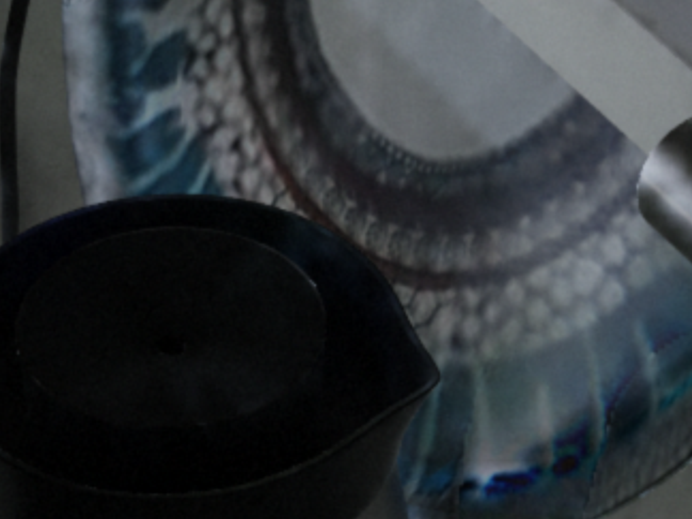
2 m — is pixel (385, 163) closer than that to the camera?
yes
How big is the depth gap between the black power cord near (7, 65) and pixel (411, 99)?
0.162 m
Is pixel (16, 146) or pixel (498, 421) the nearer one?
pixel (498, 421)
